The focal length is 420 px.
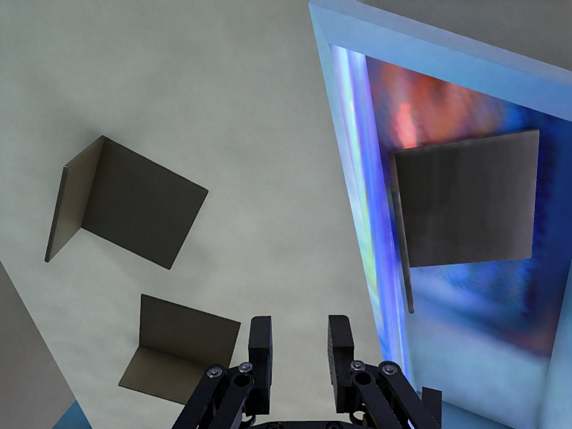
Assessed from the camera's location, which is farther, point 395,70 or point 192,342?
point 192,342

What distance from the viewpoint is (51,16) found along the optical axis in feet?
0.696

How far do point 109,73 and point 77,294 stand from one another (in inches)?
7.61

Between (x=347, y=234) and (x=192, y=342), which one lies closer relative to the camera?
(x=347, y=234)

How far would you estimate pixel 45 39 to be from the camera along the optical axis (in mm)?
219

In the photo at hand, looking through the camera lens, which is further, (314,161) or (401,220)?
(314,161)

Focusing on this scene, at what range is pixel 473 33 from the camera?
186 millimetres

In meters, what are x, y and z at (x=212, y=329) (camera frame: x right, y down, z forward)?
(-0.058, 0.091, 0.333)

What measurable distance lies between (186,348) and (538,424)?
0.285m

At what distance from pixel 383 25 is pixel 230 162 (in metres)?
0.140

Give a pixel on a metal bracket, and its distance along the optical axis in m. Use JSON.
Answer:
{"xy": [156, 362], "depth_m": 0.355}

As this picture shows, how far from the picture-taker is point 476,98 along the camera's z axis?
0.651 ft

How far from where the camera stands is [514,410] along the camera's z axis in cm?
32.6

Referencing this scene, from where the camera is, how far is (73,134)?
251 millimetres

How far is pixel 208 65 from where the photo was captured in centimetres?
21.3

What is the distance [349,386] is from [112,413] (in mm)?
398

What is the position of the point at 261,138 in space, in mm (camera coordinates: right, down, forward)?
(-13, -42, 232)

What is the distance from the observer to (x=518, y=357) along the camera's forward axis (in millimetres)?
292
